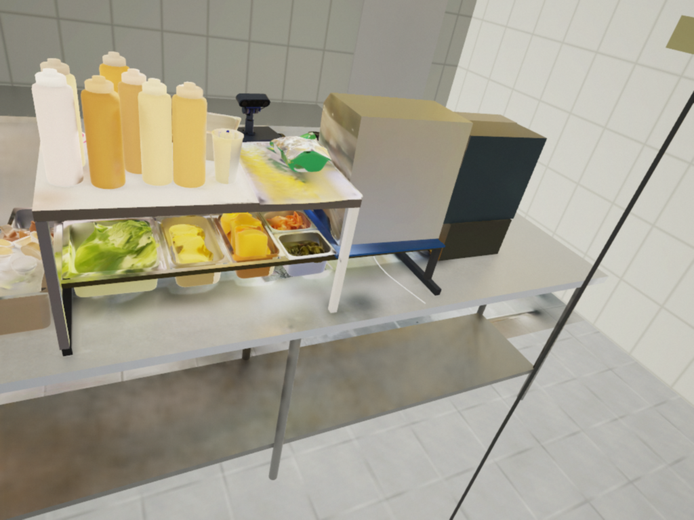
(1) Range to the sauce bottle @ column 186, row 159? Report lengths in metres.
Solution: 1.27 m
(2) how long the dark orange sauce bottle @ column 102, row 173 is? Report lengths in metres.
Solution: 0.24 m
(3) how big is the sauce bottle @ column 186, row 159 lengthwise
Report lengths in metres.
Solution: 0.25 m
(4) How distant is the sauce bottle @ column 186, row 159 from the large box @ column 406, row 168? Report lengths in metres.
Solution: 0.73 m
